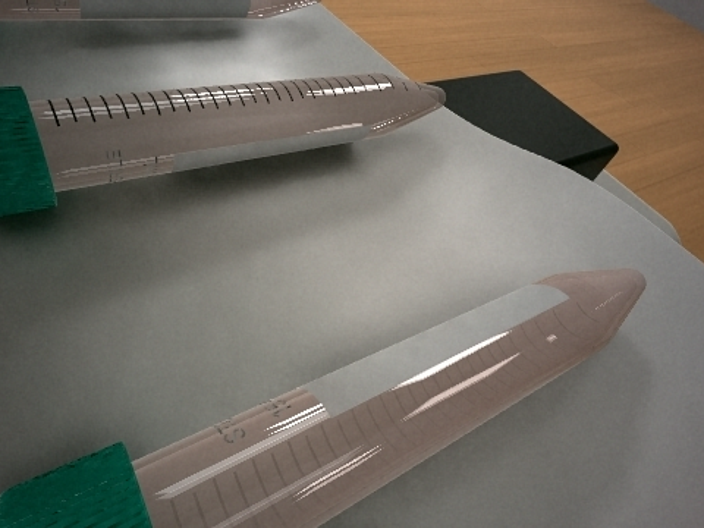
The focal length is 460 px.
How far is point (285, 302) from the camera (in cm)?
9.1
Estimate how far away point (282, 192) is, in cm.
11.1
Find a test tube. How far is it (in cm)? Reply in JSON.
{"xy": [239, 475], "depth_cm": 5.2}
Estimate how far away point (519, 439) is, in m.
0.083
